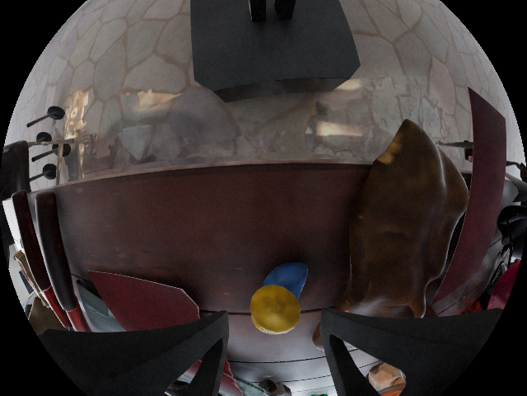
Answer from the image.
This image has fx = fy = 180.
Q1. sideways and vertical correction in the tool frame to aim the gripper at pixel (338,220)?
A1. right 1.4 inches, then up 1.9 inches

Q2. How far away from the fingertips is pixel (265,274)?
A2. 1.4 inches

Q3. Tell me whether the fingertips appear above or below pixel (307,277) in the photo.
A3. below

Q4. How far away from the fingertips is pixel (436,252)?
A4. 4.9 inches

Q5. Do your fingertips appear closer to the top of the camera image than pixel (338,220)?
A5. no

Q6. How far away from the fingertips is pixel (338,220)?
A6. 2.5 inches

